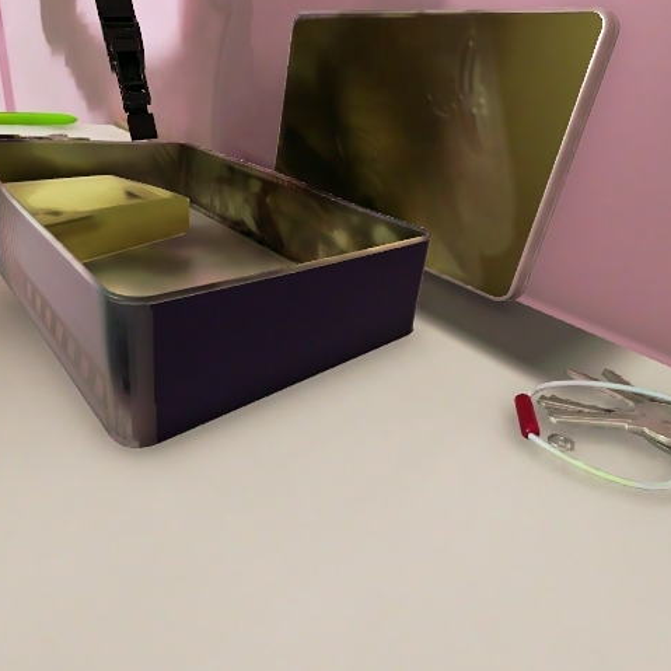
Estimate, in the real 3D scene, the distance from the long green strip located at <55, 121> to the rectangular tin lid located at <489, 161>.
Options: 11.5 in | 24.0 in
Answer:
24.0 in
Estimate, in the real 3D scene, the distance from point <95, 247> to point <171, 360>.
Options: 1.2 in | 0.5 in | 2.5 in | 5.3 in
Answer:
5.3 in
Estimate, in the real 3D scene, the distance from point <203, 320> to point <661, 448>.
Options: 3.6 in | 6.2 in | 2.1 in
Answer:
6.2 in
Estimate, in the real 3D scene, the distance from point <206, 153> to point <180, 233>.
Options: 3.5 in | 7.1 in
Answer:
3.5 in
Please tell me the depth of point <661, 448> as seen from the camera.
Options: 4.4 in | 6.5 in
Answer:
6.5 in
